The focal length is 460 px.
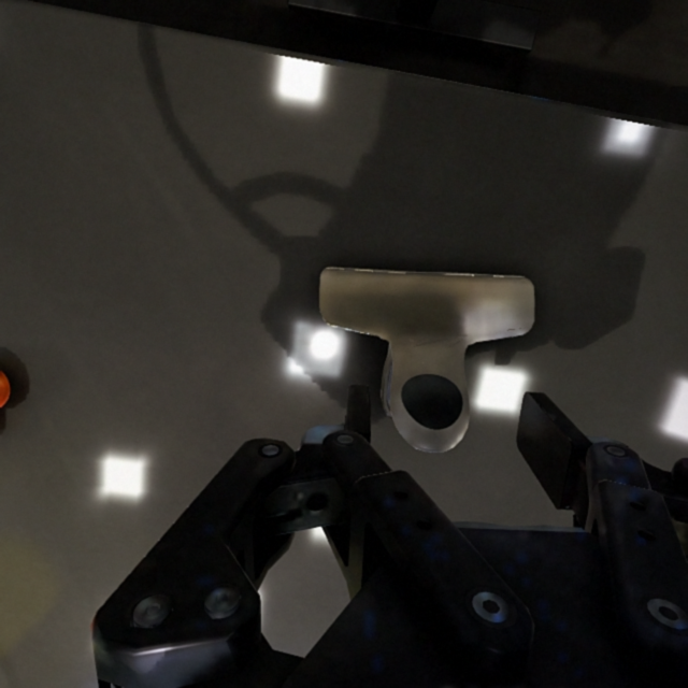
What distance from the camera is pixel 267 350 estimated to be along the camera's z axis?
0.692 feet

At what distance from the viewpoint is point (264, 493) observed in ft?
0.330

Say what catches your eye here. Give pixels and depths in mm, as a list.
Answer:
- clip (430, 363): 178 mm

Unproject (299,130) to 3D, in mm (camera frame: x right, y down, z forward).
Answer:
(-18, -86, 186)

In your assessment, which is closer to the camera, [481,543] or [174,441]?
[481,543]

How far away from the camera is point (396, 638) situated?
0.067 meters

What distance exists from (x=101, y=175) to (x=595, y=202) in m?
0.204

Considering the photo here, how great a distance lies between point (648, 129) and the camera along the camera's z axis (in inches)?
7.20

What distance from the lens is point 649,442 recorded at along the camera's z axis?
0.219 m

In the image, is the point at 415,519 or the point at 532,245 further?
the point at 532,245

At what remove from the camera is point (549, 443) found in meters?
0.138

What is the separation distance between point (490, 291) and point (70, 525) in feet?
0.776

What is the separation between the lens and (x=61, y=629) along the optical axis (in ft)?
0.843

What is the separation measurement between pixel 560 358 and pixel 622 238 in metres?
0.056

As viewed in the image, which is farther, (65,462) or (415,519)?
(65,462)

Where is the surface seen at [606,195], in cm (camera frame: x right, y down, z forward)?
(10.8, -6.1, 19.0)

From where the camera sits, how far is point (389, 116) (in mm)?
184

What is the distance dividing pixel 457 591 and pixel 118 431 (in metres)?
0.200
